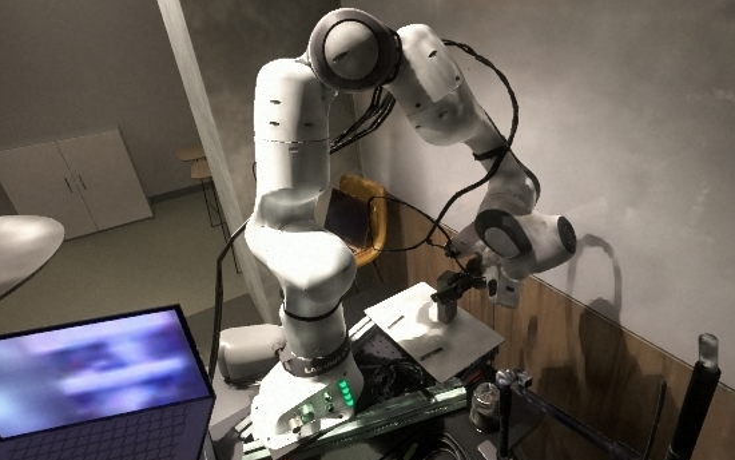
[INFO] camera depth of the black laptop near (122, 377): 74 centimeters.
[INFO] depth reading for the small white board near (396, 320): 99 centimeters.
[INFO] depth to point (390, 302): 106 centimeters.
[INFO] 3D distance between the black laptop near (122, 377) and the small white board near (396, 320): 55 centimeters.
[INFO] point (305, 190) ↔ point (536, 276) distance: 84 centimeters.
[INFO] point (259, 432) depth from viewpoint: 78 centimeters.
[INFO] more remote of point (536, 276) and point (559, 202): Point (536, 276).
